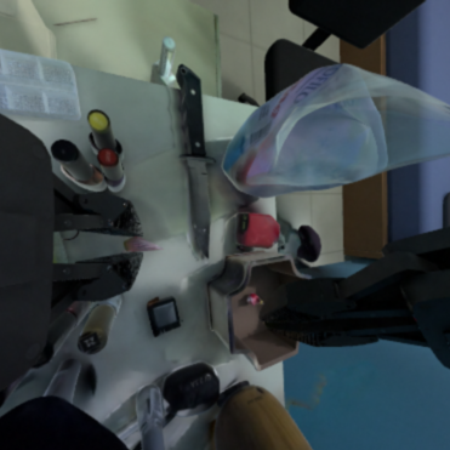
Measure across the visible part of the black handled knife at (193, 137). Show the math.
True size ≈ 19.8 cm
Edges: (180, 64), (209, 225)
Apparent size = √((209 − 180)² + (225 − 64)²) = 164 px
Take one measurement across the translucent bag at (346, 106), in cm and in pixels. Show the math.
True size ≈ 8.5 cm
Edges: (335, 64), (365, 178)
Apparent size = √((365 − 335)² + (178 − 64)²) = 118 px
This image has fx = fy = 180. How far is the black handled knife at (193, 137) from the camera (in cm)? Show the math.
Distance from the camera = focal length × true size / apparent size = 180 × 19.8 / 164 = 21.7 cm
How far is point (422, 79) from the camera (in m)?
1.116
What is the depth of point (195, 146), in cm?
23.0
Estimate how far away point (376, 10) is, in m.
0.627
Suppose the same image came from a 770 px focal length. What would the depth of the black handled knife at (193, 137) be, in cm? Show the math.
Distance from the camera = focal length × true size / apparent size = 770 × 19.8 / 164 = 93.0 cm
